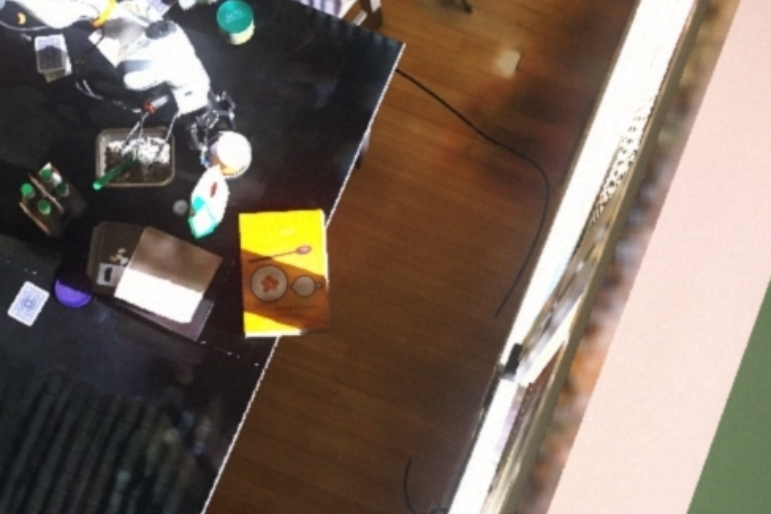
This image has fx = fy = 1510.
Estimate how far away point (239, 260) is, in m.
3.562
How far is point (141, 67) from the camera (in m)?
3.282
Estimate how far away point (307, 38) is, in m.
3.677
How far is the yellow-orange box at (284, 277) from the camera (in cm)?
359.7
